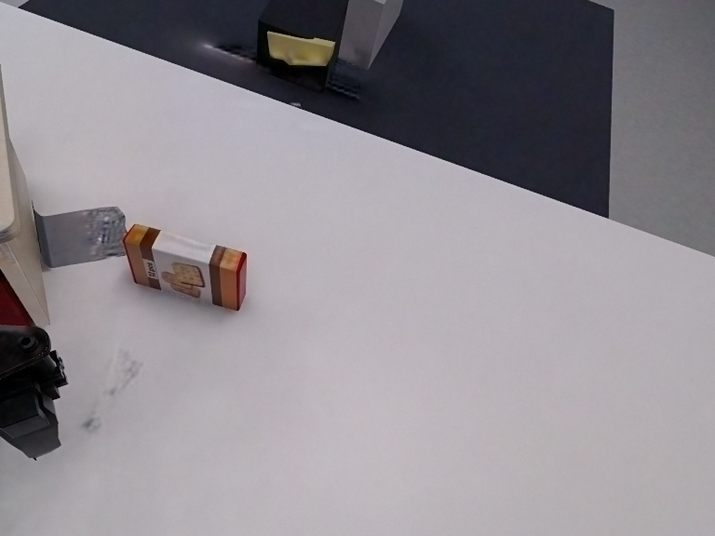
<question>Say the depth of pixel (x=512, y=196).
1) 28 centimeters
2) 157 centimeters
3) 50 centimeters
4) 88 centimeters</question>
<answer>3</answer>
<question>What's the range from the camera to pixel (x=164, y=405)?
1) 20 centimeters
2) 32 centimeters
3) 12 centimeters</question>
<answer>2</answer>
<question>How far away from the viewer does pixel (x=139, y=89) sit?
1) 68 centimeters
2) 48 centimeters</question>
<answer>2</answer>
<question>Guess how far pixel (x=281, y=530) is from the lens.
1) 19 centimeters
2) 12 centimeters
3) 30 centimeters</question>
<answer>3</answer>
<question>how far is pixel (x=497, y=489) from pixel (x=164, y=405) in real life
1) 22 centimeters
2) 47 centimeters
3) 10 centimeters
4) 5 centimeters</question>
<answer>1</answer>
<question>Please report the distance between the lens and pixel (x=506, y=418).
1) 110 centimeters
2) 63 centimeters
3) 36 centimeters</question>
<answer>3</answer>
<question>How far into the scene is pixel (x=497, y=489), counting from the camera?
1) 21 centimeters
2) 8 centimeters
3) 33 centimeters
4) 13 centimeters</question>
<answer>3</answer>
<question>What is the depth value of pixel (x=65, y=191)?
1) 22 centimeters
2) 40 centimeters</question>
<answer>2</answer>
